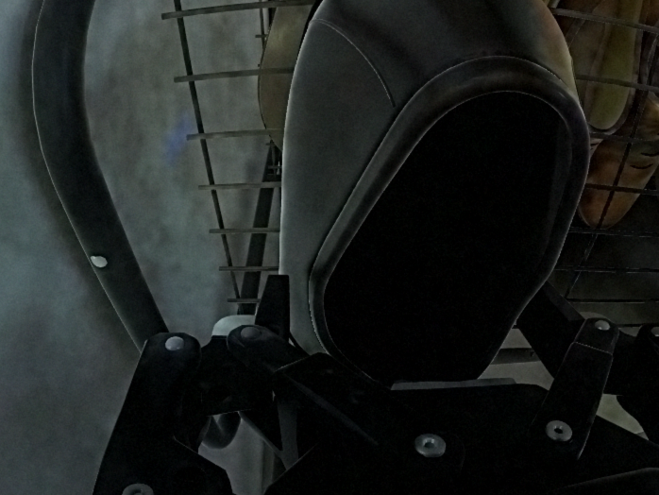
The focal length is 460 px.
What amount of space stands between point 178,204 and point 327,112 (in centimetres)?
16.3

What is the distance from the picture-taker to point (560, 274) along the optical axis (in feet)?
1.751

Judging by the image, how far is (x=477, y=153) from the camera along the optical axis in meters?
0.159

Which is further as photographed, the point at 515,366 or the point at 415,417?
the point at 515,366

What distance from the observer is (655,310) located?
1.404ft

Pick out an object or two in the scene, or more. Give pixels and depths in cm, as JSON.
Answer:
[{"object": "shoe rack", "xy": [64, 51], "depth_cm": 9.3}, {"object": "dark shoe", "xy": [392, 210], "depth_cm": 18.3}]

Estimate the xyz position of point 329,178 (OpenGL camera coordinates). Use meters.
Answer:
(0.000, 0.018, -0.116)

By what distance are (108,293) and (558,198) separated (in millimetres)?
137

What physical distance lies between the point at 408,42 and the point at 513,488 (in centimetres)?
8.4

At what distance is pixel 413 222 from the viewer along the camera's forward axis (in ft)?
0.618

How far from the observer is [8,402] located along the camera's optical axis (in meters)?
0.098

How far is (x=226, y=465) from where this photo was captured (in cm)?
33.7

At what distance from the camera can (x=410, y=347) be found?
0.285m

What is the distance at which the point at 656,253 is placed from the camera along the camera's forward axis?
48.6 centimetres

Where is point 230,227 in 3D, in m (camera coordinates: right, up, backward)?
(-0.083, 0.017, -0.380)

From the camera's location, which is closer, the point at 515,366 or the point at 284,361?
the point at 284,361

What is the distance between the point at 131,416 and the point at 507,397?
80mm

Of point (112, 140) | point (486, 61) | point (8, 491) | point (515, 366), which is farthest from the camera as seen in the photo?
point (515, 366)
